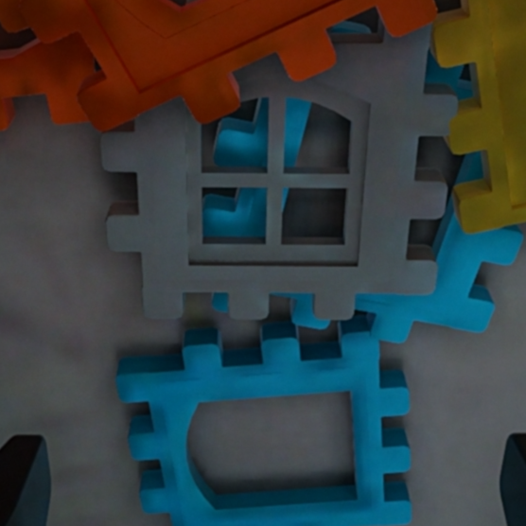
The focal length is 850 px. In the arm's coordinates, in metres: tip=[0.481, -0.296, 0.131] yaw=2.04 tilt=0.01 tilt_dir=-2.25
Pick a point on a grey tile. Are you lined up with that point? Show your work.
Grey tile: pixel (264, 266)
Going straight down, the gripper lands at: (267, 282)
Gap right in the image: about -0.001 m
Gap up in the image: about 0.011 m
Image right, in the arm's axes = (cos(yaw), sin(yaw)) = (cos(2.04), sin(2.04)) = (-0.452, 0.892)
Image up, in the arm's axes = (-sin(yaw), cos(yaw)) = (-0.892, -0.452)
Move = gap right * image right + gap up * image up = -0.001 * (-0.452, 0.892) + 0.011 * (-0.892, -0.452) = (-0.009, -0.006) m
Target = tip + move = (0.481, -0.296) + (-0.009, -0.006) = (0.472, -0.302) m
Length of the move = sqrt((-0.009)^2 + (-0.006)^2) = 0.011 m
Lined up (within 0.02 m)? 0.011 < 0.02, so yes
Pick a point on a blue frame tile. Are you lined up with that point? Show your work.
Blue frame tile: pixel (166, 424)
Going straight down, the gripper lands at: (267, 282)
Gap right in the image: about -0.018 m
Gap up in the image: about -0.028 m
Image right, in the arm's axes = (cos(yaw), sin(yaw)) = (cos(2.04), sin(2.04)) = (-0.452, 0.892)
Image up, in the arm's axes = (-sin(yaw), cos(yaw)) = (-0.892, -0.452)
Move = gap right * image right + gap up * image up = -0.018 * (-0.452, 0.892) + (-0.028) * (-0.892, -0.452) = (0.033, -0.003) m
Target = tip + move = (0.481, -0.296) + (0.033, -0.003) = (0.514, -0.299) m
Length of the move = sqrt(0.033^2 + (-0.003)^2) = 0.033 m
Lined up (within 0.02 m)? 0.033 >= 0.02, so no
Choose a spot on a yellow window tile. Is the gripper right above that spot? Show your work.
Yellow window tile: pixel (513, 106)
Going straight down, the gripper lands at: (267, 282)
Gap right in the image: about 0.036 m
Gap up in the image: about 0.039 m
Image right, in the arm's axes = (cos(yaw), sin(yaw)) = (cos(2.04), sin(2.04)) = (-0.452, 0.892)
Image up, in the arm's axes = (-sin(yaw), cos(yaw)) = (-0.892, -0.452)
Move = gap right * image right + gap up * image up = 0.036 * (-0.452, 0.892) + 0.039 * (-0.892, -0.452) = (-0.051, 0.014) m
Target = tip + move = (0.481, -0.296) + (-0.051, 0.014) = (0.430, -0.282) m
Length of the move = sqrt((-0.051)^2 + 0.014^2) = 0.053 m
Lined up (within 0.02 m)? 0.053 >= 0.02, so no
